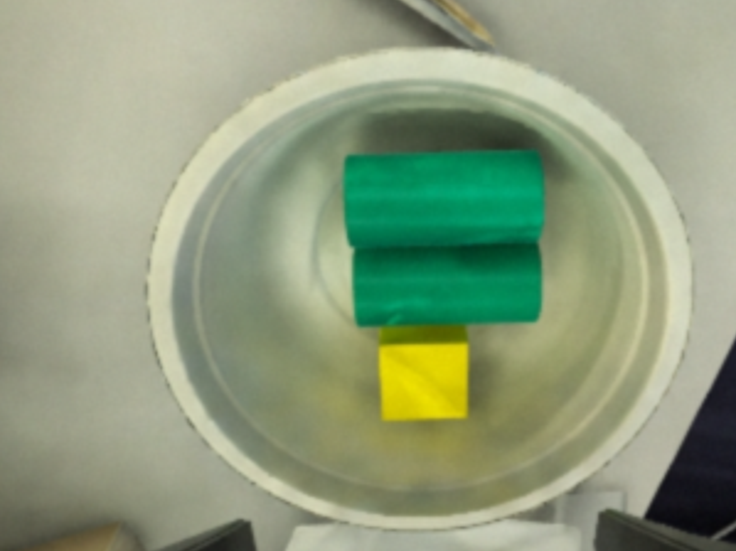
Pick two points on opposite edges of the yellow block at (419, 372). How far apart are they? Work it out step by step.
Real size ≈ 2.9 cm
Edge pixels: (379, 372), (467, 372)
Size in the image = 467 − 379 = 88 px
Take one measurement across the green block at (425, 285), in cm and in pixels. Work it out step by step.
Real size ≈ 5.9 cm
Edge pixels: (352, 288), (541, 282)
Size in the image = √((541 − 352)² + (288 − 282)²) = 189 px
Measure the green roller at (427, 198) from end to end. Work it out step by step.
Real size ≈ 5.9 cm
Edge pixels: (345, 201), (543, 195)
Size in the image = √((543 − 345)² + (201 − 195)²) = 198 px
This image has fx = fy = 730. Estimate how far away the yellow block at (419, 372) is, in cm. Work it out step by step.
Depth = focal length × real size / size in the image = 730 × 2.9 / 88 = 24.1 cm
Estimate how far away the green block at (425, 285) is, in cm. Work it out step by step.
Depth = focal length × real size / size in the image = 730 × 5.9 / 189 = 22.8 cm
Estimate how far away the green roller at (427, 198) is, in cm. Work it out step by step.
Depth = focal length × real size / size in the image = 730 × 5.9 / 198 = 21.8 cm
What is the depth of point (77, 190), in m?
0.248
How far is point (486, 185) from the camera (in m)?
0.216
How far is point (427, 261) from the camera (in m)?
0.229
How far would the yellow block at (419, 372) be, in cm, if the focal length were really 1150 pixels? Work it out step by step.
Depth = focal length × real size / size in the image = 1150 × 2.9 / 88 = 37.9 cm
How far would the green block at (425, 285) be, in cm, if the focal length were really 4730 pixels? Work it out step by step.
Depth = focal length × real size / size in the image = 4730 × 5.9 / 189 = 147.7 cm
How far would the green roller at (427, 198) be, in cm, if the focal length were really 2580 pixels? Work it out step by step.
Depth = focal length × real size / size in the image = 2580 × 5.9 / 198 = 76.9 cm
